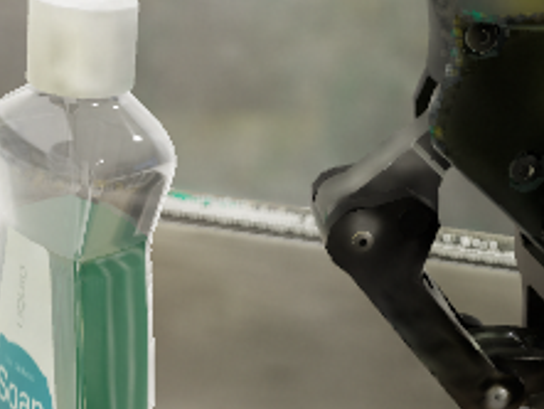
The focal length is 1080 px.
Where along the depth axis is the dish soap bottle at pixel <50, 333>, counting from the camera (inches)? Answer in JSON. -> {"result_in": 9}
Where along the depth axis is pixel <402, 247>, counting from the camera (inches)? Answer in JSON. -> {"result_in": 8}
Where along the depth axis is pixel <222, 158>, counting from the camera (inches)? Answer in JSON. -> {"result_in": 16}
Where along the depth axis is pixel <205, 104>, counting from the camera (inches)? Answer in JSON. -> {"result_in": 16}
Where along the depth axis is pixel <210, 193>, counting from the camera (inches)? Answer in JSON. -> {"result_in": 16}
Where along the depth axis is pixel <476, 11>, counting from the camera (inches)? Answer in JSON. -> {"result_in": 8}
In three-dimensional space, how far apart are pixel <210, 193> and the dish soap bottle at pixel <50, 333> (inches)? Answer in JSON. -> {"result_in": 7}
